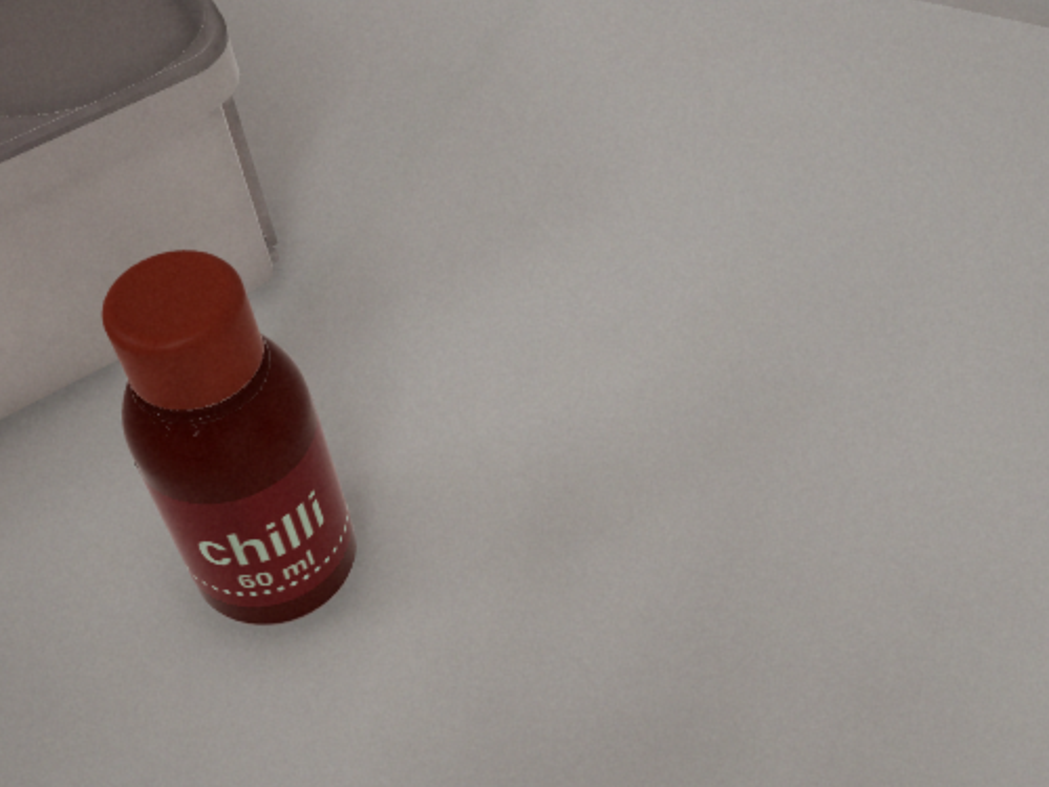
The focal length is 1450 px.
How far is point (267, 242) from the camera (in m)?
0.450
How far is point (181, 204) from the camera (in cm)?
40.8
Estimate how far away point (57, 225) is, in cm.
38.8
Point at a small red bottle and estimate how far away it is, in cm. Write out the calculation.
Pixel: (225, 481)
Endpoints: (161, 519), (331, 458)
Apparent size = √((331 - 161)² + (519 - 458)²) = 181 px
Real size ≈ 4.2 cm
Depth = focal length × real size / apparent size = 1450 × 4.2 / 181 = 33.6 cm
